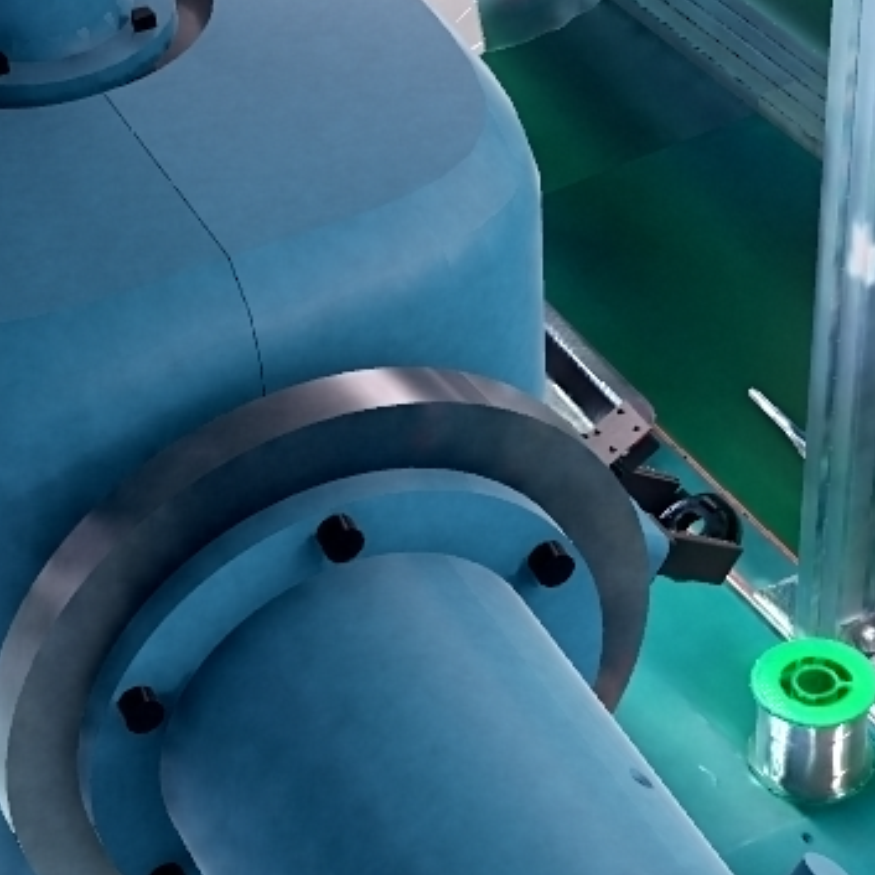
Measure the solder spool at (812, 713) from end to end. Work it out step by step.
Physical size ≈ 8.6 cm
Edges: (807, 802), (818, 640)
Apparent size = √((818 − 807)² + (802 − 640)²) = 162 px
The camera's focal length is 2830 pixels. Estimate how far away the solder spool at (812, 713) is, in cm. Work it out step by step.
Depth = focal length × physical size ÷ apparent size = 2830 × 8.6 ÷ 162 = 150.2 cm
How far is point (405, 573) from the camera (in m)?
0.666
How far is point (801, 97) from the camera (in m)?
1.958
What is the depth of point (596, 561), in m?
0.712
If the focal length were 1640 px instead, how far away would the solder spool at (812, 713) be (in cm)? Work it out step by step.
Depth = focal length × physical size ÷ apparent size = 1640 × 8.6 ÷ 162 = 87.1 cm
